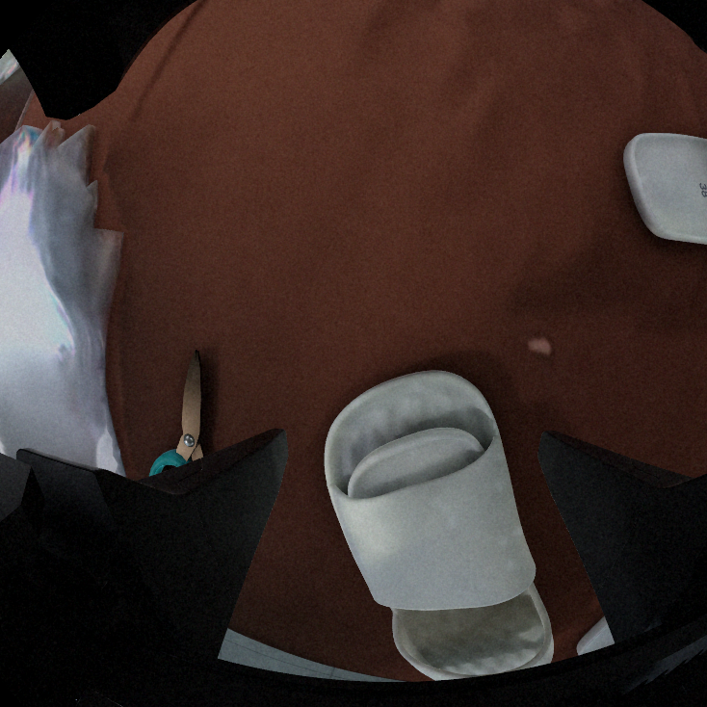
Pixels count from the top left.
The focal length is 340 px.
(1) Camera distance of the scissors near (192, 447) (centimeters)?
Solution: 19.9 centimeters
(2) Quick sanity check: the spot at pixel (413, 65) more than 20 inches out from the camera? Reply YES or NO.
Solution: NO
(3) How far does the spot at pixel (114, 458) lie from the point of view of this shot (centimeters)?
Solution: 21.7 centimeters
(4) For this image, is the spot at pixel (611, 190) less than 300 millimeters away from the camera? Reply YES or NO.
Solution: YES
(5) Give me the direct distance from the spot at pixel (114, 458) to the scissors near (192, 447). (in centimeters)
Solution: 9.0 centimeters
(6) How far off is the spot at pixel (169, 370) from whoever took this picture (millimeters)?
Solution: 204 millimeters
